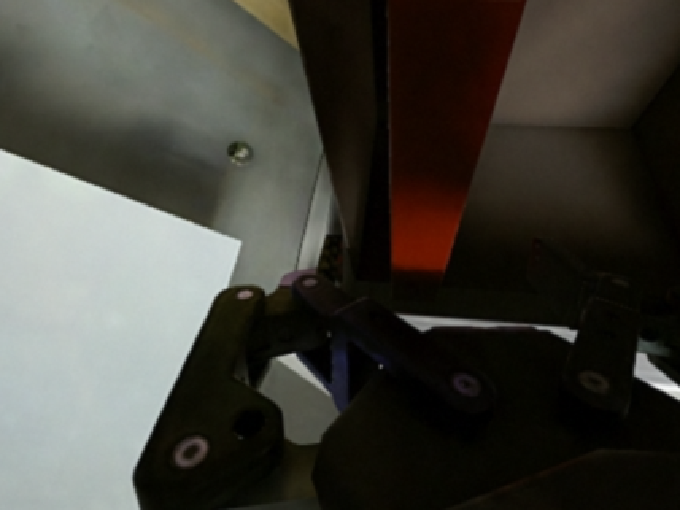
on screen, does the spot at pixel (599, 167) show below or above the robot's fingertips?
above
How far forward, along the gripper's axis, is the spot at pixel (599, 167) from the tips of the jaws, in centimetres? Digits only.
23.9
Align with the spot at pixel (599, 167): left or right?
right
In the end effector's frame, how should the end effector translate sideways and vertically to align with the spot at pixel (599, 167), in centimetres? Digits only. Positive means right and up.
(23.9, -1.9)
